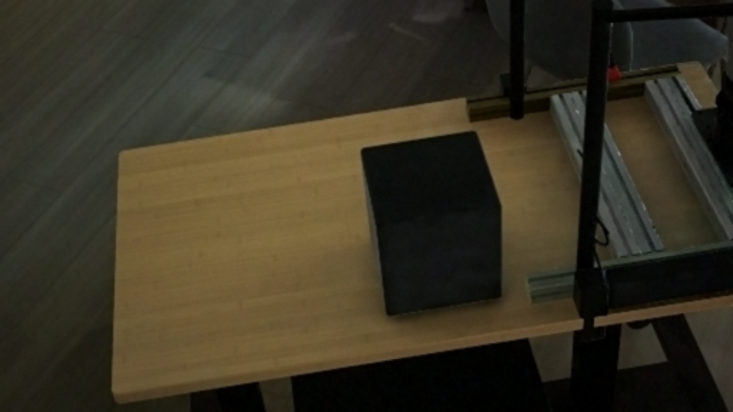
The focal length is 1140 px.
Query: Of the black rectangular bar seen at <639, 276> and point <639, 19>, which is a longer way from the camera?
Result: I think the black rectangular bar seen at <639, 276>.
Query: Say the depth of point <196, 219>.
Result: That's 2.03 m.
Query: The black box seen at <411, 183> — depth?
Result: The camera is 1.73 m from the black box seen at <411, 183>.
